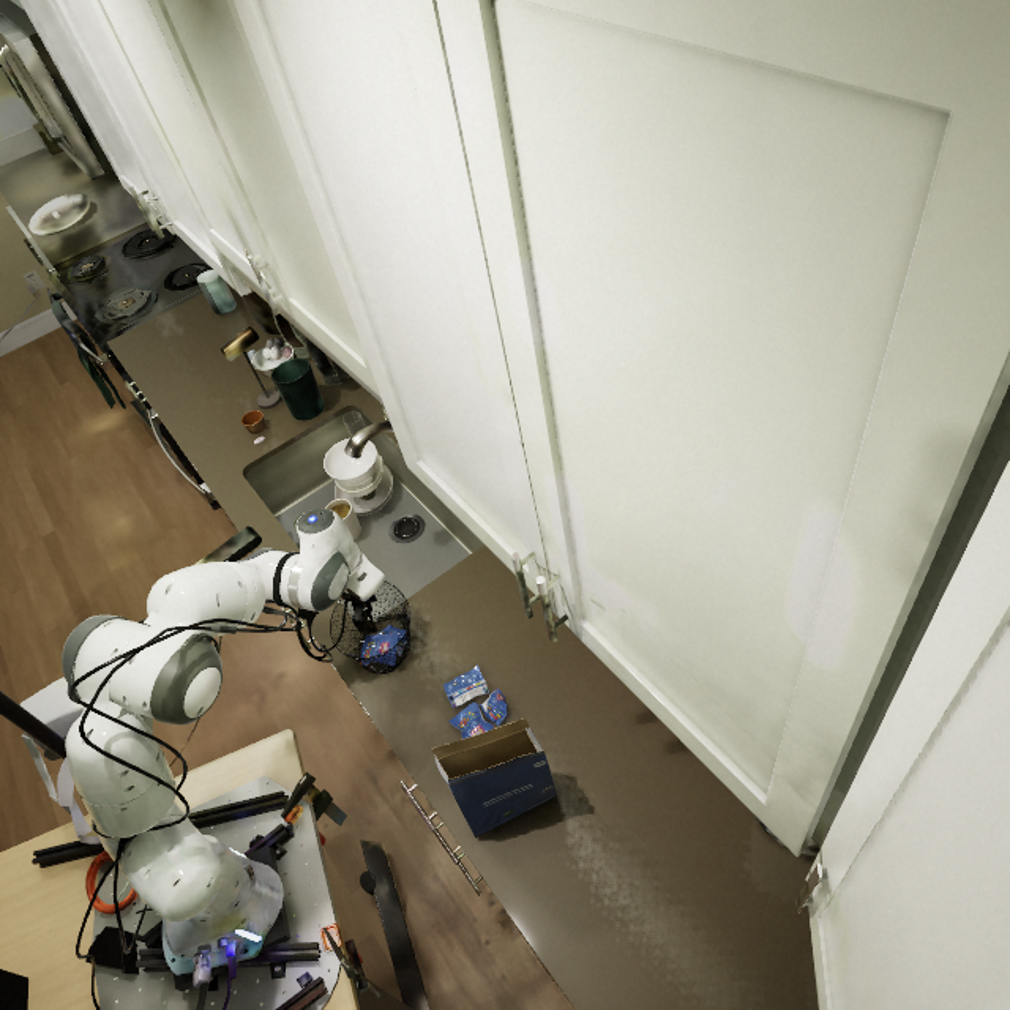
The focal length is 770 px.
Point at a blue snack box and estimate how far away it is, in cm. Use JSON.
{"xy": [515, 783], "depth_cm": 134.7}
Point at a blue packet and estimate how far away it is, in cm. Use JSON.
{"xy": [467, 684], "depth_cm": 163.5}
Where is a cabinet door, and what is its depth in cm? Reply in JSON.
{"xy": [411, 259], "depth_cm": 90.3}
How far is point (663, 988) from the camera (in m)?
1.234
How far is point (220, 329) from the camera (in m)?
2.696
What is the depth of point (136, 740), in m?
0.998
